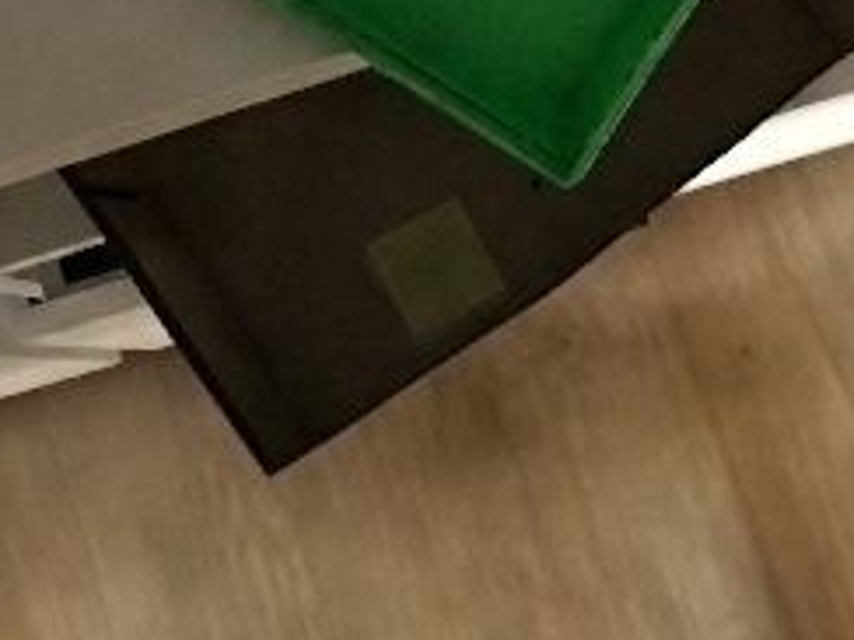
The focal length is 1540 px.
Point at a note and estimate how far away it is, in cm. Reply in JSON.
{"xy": [421, 257], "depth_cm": 70.5}
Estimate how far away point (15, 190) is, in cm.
74.7
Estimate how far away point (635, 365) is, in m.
1.073
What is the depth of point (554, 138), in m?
0.492
